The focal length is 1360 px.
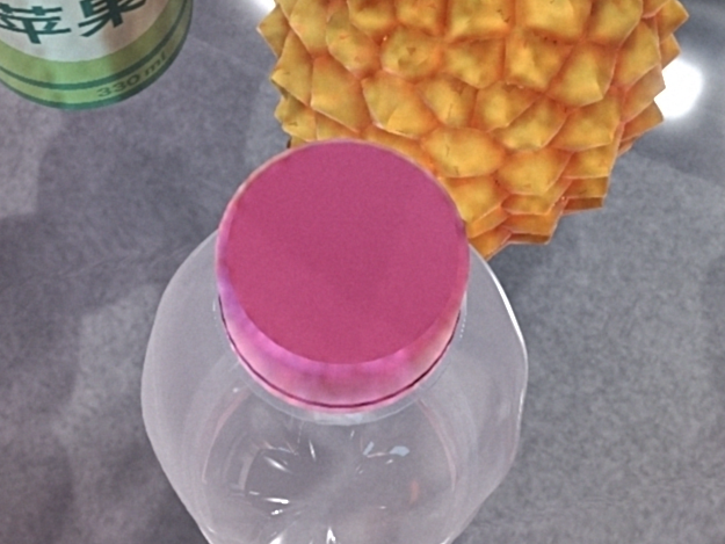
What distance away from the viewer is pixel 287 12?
0.31 meters

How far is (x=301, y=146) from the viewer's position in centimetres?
16.3

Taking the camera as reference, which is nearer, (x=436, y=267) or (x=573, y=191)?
(x=436, y=267)

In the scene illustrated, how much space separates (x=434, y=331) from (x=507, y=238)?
0.652ft

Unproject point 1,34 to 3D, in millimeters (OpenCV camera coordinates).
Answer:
(-94, -62, 353)

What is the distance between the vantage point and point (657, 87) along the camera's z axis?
12.29 inches

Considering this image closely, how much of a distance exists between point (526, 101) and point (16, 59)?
153 mm

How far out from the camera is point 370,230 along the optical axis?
0.522ft

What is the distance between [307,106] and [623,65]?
0.07 meters

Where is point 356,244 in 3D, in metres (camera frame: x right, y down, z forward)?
(-0.001, -0.003, 0.159)

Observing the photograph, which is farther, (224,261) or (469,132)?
(469,132)

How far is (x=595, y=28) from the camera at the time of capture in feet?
0.92

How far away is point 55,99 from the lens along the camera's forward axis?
0.39 m

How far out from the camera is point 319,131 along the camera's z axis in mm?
319

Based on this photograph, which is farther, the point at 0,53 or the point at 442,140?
the point at 0,53

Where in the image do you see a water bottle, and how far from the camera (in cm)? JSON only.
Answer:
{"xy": [403, 390], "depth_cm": 16.9}

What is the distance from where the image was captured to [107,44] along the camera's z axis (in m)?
0.36
